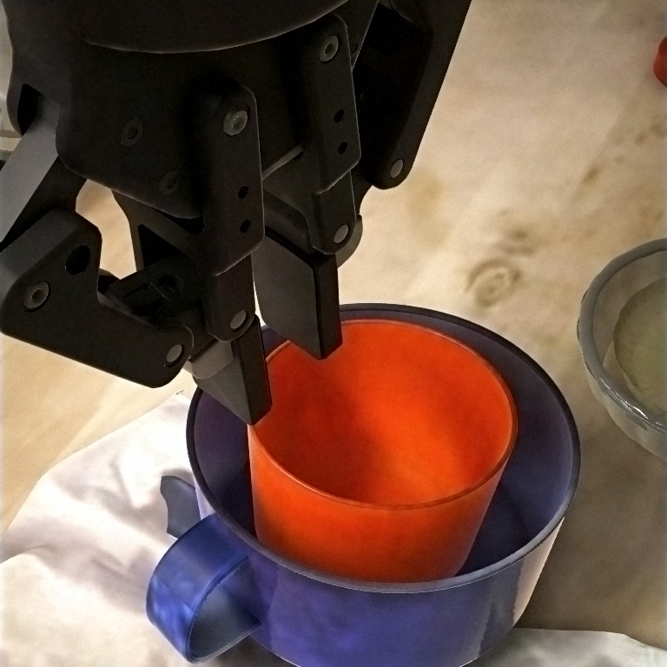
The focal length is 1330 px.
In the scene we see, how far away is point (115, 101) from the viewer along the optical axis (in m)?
0.22

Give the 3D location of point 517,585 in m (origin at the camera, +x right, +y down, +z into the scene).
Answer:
(0.047, 0.065, 0.342)

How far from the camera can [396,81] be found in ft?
0.95

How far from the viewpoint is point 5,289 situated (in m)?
0.22

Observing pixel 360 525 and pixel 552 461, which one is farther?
pixel 552 461

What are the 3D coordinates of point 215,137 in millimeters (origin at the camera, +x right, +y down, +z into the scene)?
(-21, -35, 236)

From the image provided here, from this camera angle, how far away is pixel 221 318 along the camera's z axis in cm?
27.7

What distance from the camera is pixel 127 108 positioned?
22.4 cm

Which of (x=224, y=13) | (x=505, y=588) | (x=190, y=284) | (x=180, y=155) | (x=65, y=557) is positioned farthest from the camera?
(x=65, y=557)

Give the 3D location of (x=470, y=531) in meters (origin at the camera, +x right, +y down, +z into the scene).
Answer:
(0.037, 0.054, 0.359)

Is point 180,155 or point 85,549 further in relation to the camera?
point 85,549

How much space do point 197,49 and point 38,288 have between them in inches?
2.00

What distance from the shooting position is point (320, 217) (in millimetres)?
286

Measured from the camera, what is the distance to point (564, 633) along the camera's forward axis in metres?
0.37

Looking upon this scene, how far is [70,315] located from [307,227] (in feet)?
0.24

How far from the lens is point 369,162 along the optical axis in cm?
29.6

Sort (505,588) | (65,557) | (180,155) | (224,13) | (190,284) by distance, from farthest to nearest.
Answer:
(65,557) > (505,588) > (190,284) > (180,155) > (224,13)

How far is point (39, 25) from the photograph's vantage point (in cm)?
21.2

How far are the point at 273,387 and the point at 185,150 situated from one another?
146 millimetres

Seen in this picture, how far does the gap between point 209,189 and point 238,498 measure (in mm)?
172

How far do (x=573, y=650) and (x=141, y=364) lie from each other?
6.44 inches

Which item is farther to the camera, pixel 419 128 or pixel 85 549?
pixel 85 549
